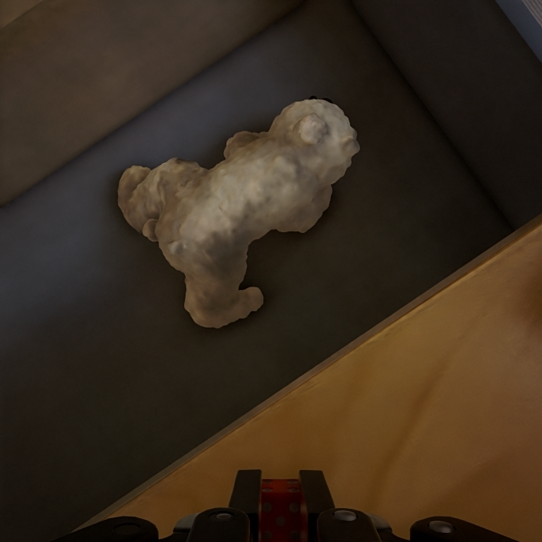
For alignment with the white plush animal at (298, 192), what lateral step should the arm take? right by 0.7 inches
Project the fingertip-to-white plush animal vector onto the approach axis: how long is it? around 8.6 inches
Along the gripper frame's vertical axis, how far is the white plush animal from where the gripper points? up by 5.4 inches
